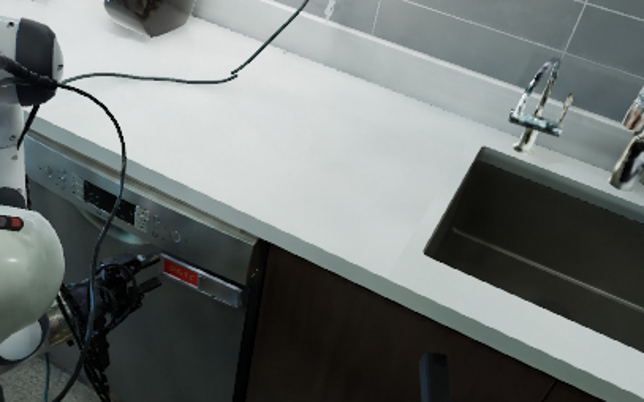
* **distance from camera to the glass jar located at (165, 13):** 144.3cm
* **the glass jar located at (165, 13) / the dirty clean magnet sign located at (166, 265) distance:** 63.0cm
* **larger camera distance the dirty clean magnet sign located at (166, 265) or the point at (140, 48):** the point at (140, 48)
* **additional distance the point at (630, 252) beyond the point at (288, 239):** 29.7cm
* **depth at the point at (350, 386):** 115.1cm
* **distance camera to the point at (269, 271):** 108.7cm
* **depth reading for the point at (176, 314):** 123.7cm
